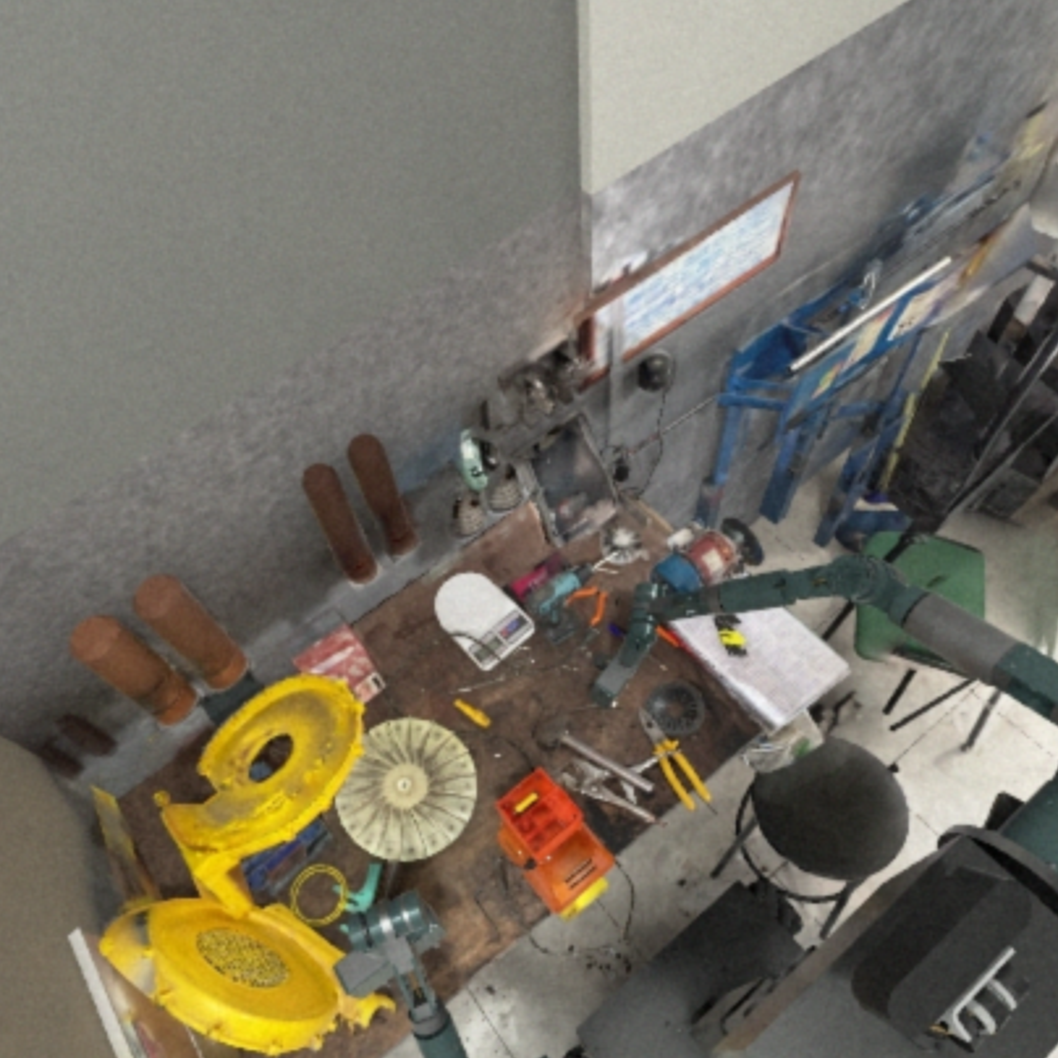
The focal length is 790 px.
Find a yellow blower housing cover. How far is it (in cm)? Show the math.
Position in the image: (336, 721)
Opposite edges: (189, 871), (333, 678)
Apparent span = √((333 - 189)² + (871 - 678)²) = 241 px
True span ≈ 40.5 cm
Distance from the camera = focal length · true span / apparent span = 790 · 40.5 / 241 = 132.8 cm
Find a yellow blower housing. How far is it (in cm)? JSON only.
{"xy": [310, 1006], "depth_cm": 116.1}
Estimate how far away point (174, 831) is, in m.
1.316
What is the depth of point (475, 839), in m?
1.446
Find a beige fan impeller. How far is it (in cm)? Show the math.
Position in the image: (388, 818)
Opposite edges: (381, 855), (438, 725)
Apparent span = √((438 - 381)² + (855 - 725)²) = 142 px
True span ≈ 26.4 cm
Distance from the camera = focal length · true span / apparent span = 790 · 26.4 / 142 = 146.9 cm
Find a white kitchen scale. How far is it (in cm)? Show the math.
Position in the image: (496, 629)
Opposite edges: (445, 582), (512, 650)
Apparent span = √((512 - 445)² + (650 - 582)²) = 95 px
True span ≈ 20.6 cm
Distance from the camera = focal length · true span / apparent span = 790 · 20.6 / 95 = 171.3 cm
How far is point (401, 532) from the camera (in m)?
1.494
